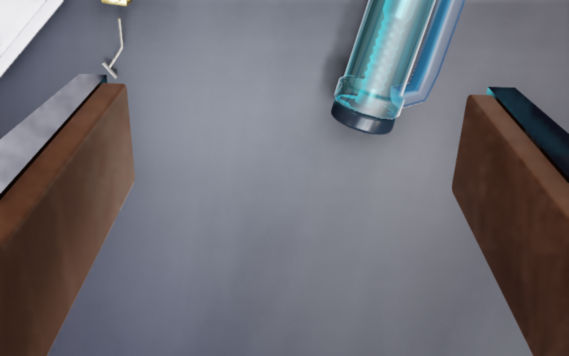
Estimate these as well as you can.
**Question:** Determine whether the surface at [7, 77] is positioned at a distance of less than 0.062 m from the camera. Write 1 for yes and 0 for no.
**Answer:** 0

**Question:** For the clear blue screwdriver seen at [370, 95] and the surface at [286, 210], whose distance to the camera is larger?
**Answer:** The surface at [286, 210].

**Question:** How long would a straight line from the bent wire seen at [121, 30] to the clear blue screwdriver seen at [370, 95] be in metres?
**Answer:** 0.054 m.

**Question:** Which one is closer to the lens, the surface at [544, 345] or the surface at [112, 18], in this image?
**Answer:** The surface at [544, 345].

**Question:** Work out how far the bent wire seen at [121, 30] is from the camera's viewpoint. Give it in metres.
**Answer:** 0.127 m.

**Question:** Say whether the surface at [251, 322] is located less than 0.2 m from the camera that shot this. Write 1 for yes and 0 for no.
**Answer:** 1

